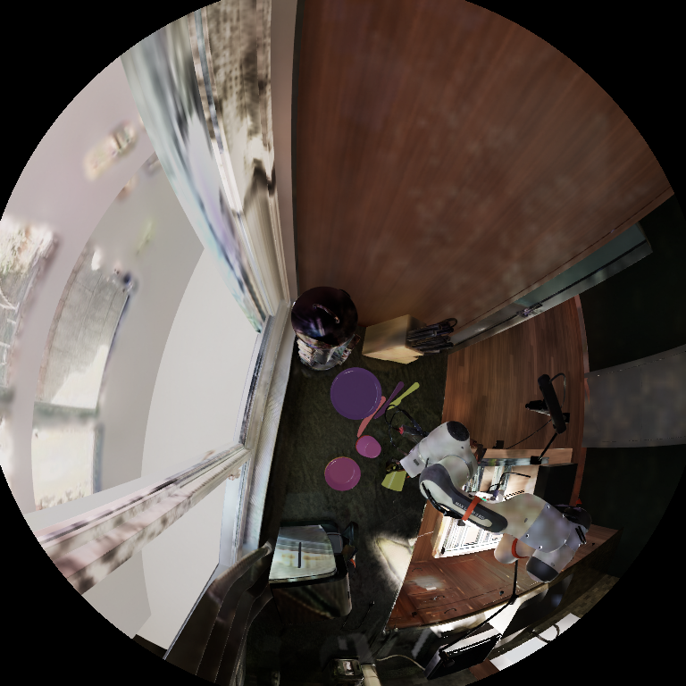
From the camera, how far is the wooden knife block near [397, 350]? -> About 30.6 in.
Distance from camera: which is greater, the spice rack near [326, 313] or the purple plate near [348, 391]? -> The purple plate.
In three-dimensional space, how far apart are the purple plate near [348, 391] and the wooden knife block near [397, 350]? -> About 9.5 in.
which is nearer, the magenta bowl near [341, 474] or the kitchen appliance near [323, 578] -> The kitchen appliance.
Is pixel [213, 588] less than 5.9 in out from the lens? Return a boolean. -> False
From where the camera is, is pixel [509, 511] the more distant one compared to pixel [463, 460]? Return a boolean. -> False
Using depth, how far is pixel [509, 511] from the kitchen appliance near [323, 578]? -> About 18.3 in.
How far is the magenta bowl near [341, 474] located from pixel [546, 401]? -> About 26.9 in.
